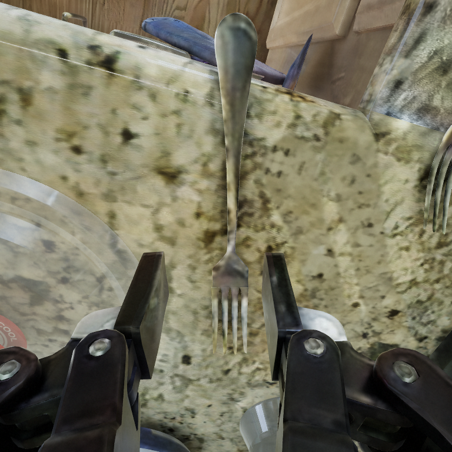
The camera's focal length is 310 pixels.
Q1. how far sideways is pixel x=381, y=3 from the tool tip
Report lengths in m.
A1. About 0.128 meters right, I think.

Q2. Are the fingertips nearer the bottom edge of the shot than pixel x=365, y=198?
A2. Yes.

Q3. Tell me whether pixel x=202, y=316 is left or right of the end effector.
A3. Pretty sure it's left.

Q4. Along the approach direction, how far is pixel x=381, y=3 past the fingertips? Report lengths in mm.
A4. It's 207 millimeters.

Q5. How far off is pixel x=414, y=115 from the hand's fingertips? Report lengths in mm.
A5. It's 142 millimeters.

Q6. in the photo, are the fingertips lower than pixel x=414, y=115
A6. Yes.

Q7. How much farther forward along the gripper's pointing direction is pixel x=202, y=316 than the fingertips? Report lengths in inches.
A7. 3.1 inches along the approach axis.

